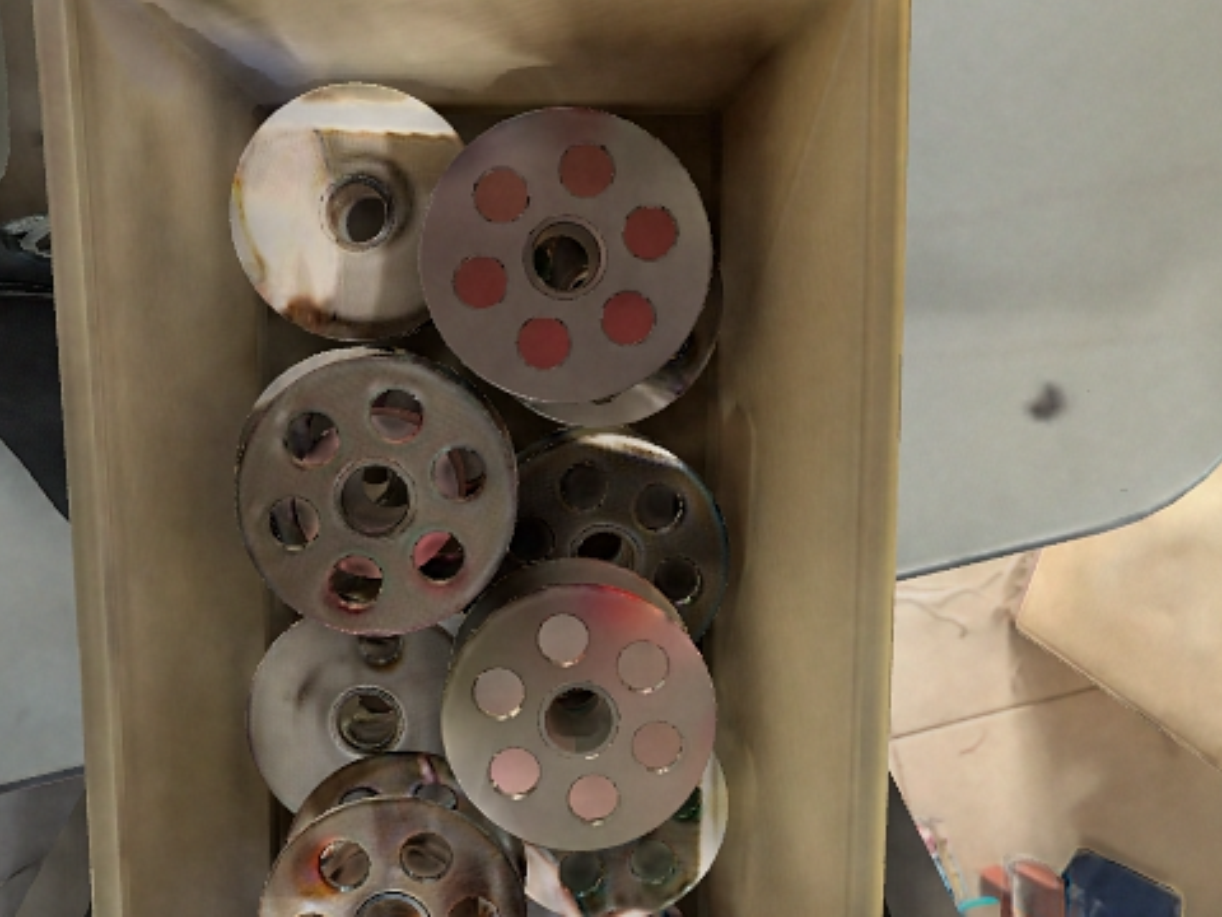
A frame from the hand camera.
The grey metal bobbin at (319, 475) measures 1.0 inches across.
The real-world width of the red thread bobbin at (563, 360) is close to 1.0 inches.
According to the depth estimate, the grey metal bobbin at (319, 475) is 3.4 inches from the camera.
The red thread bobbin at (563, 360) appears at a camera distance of 3.4 inches.
